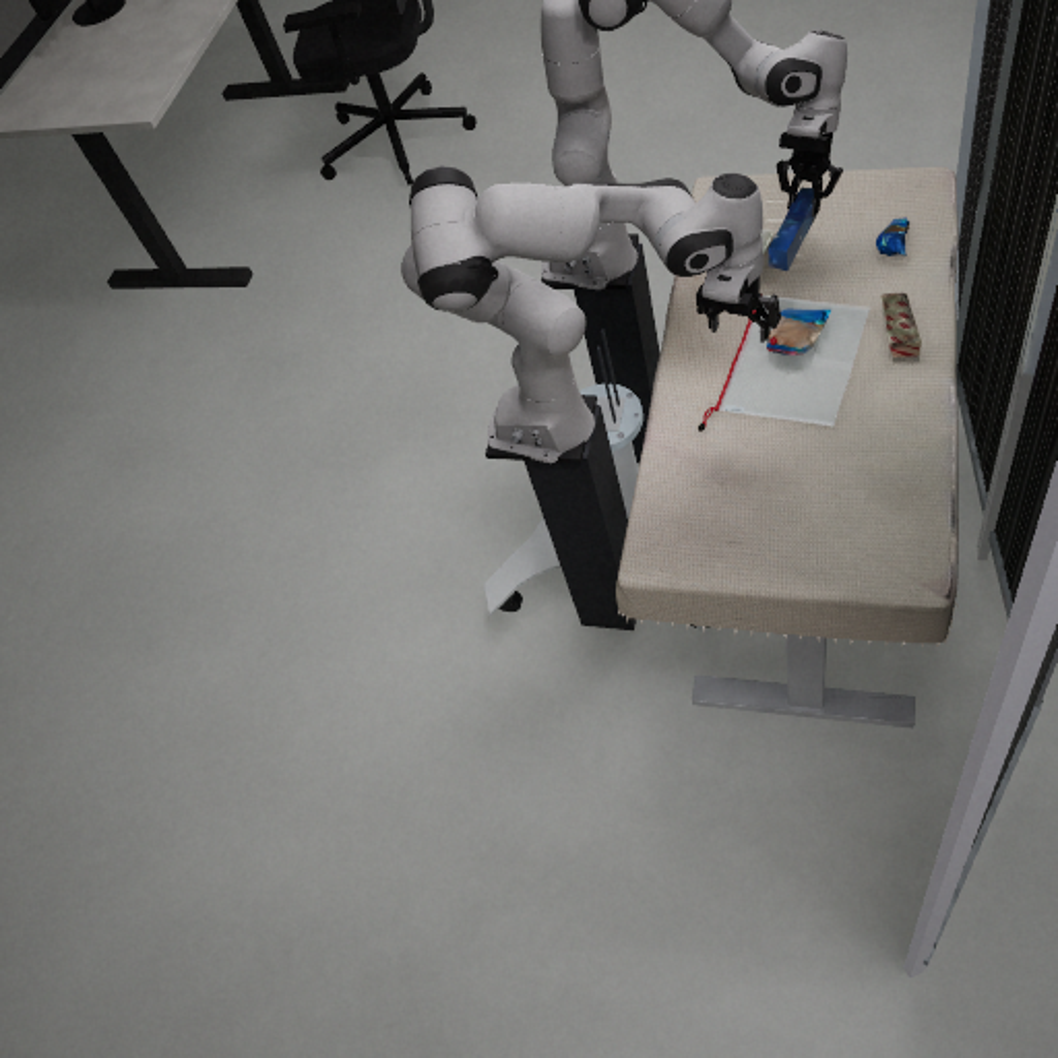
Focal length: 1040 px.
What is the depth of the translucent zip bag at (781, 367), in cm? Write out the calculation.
Real size ≈ 23.6 cm
Opposite edges: (735, 353), (845, 388)
Size in pixels = √((845 − 735)² + (388 − 353)²) = 115 px
Distance = focal length × real size ÷ size in pixels = 1040 × 23.6 ÷ 115 = 213.4 cm
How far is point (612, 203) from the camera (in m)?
1.66
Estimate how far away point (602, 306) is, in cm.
243.6
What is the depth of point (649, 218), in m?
1.69
